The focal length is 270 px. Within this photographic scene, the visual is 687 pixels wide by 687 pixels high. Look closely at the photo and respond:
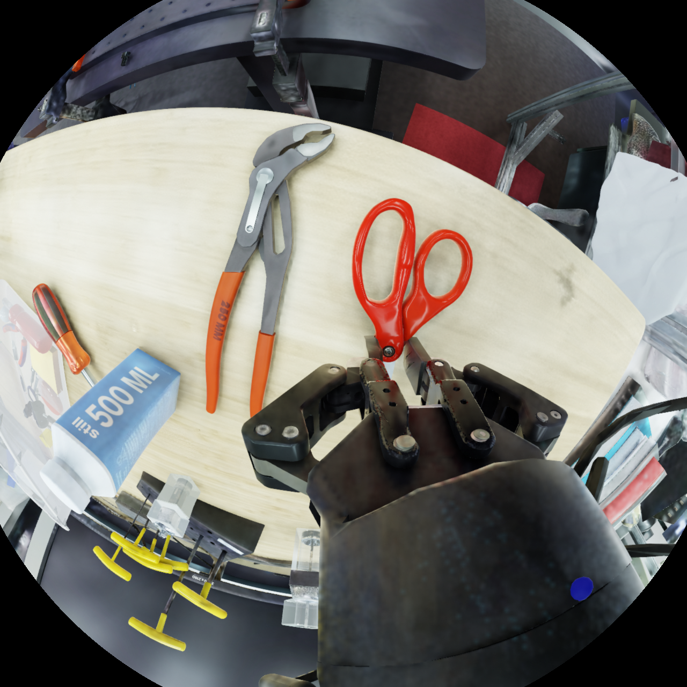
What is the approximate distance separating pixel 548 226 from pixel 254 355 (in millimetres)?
256

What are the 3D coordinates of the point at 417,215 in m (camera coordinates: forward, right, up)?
(0.157, 0.049, 0.084)

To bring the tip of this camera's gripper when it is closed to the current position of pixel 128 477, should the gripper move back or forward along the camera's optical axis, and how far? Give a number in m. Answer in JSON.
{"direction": "forward", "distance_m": 0.128}

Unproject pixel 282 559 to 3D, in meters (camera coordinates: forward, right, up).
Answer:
(0.393, -0.120, -0.421)

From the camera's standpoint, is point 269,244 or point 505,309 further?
point 505,309

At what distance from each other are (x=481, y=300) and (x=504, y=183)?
91.6 cm

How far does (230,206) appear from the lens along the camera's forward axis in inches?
6.03

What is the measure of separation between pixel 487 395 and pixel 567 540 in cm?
10.7

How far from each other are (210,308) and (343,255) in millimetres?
107

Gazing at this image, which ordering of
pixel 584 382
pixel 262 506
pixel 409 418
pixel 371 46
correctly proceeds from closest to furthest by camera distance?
pixel 409 418 → pixel 371 46 → pixel 584 382 → pixel 262 506

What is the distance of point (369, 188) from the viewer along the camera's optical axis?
0.492 ft

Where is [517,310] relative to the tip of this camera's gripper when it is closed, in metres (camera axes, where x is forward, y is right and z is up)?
(0.010, 0.109, 0.030)

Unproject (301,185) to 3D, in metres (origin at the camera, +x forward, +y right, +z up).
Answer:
(0.149, -0.027, 0.101)

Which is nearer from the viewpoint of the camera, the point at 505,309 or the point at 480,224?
the point at 480,224

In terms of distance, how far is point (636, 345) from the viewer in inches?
7.70

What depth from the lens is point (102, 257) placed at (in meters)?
0.161

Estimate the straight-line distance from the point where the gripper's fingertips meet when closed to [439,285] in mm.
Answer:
58

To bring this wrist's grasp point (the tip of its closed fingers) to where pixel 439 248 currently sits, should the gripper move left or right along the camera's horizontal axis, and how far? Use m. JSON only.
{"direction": "right", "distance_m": 0.035}

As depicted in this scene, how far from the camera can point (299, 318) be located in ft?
0.616

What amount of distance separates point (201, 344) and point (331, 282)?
11.8cm

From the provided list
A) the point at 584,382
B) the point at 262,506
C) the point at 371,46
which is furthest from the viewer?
the point at 262,506

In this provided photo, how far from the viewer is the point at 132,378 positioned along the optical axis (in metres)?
0.169

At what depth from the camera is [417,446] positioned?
7.3cm

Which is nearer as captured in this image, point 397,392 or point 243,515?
point 397,392

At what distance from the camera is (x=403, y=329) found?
16.3 centimetres

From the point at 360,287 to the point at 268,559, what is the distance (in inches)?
21.06

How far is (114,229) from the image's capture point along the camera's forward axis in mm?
152
